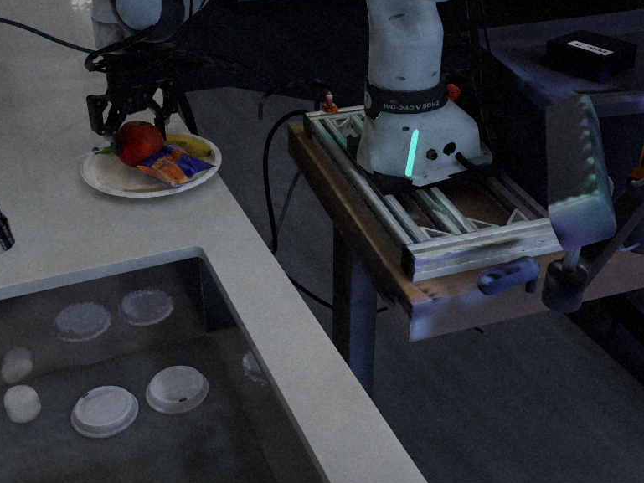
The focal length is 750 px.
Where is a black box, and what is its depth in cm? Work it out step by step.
Location: (569, 48)
Edge pixels: (546, 43), (633, 66)
Apparent span = √((633 - 546)² + (66 - 43)²) = 90 px
Actual span ≈ 14.8 cm
Depth = focal length · actual span / apparent span = 750 · 14.8 / 90 = 123.3 cm
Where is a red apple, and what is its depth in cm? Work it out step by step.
Location: (135, 147)
Edge pixels: (121, 153), (155, 126)
Apparent span = √((155 - 121)² + (153 - 126)²) = 43 px
Actual span ≈ 7.0 cm
Depth = focal length · actual span / apparent span = 750 · 7.0 / 43 = 122.1 cm
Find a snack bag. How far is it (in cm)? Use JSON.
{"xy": [165, 164], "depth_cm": 118.0}
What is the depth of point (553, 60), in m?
1.219
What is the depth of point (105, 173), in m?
1.238
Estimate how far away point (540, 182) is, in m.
1.156
